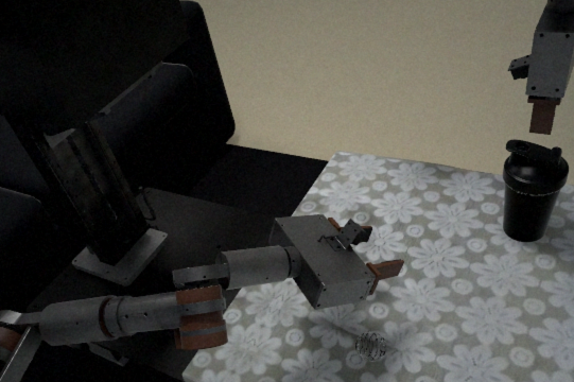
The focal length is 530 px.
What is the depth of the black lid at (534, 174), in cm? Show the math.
True size ≈ 7.5 cm
Opposite edges: (531, 195), (539, 145)
Size in the image = √((539 - 531)² + (195 - 145)²) = 51 px
Distance = focal length · true size / size in the image = 530 · 7.5 / 51 = 77.9 cm
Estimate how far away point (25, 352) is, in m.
0.71
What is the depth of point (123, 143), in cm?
167.0
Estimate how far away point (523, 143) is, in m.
0.80
